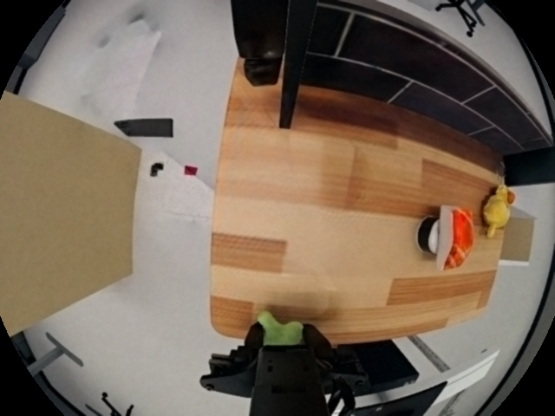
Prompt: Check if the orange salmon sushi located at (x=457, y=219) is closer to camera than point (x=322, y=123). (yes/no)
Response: yes

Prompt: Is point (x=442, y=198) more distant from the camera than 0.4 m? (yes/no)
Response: no

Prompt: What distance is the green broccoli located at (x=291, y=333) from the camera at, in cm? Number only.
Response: 13.8

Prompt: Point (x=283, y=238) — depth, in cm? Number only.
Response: 16.9

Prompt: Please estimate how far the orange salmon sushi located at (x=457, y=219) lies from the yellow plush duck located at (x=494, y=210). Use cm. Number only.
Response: 11.2

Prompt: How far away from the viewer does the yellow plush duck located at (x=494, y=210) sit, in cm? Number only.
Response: 14.1

